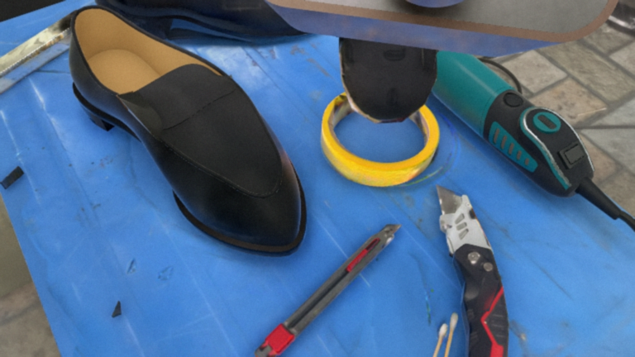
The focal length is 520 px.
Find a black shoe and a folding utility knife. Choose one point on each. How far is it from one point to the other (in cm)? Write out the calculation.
Black shoe: pixel (200, 144), depth ≈ 38.1 cm
Folding utility knife: pixel (461, 242), depth ≈ 38.5 cm
Offset across the image ≈ 20.7 cm
Depth offset = 38.5 - 38.1 = 0.4 cm
Total distance = √(offset across the image² + depth offset²) = √(20.7² + 0.4²) = 20.7 cm
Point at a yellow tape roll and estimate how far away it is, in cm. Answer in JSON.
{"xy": [354, 164], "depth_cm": 41.6}
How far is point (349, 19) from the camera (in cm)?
22.2
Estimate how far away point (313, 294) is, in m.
0.36
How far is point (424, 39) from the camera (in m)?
0.26
